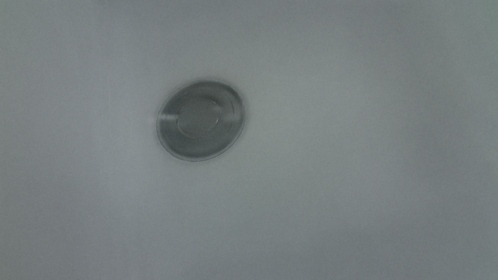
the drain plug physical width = 69 mm
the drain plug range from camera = 359 mm
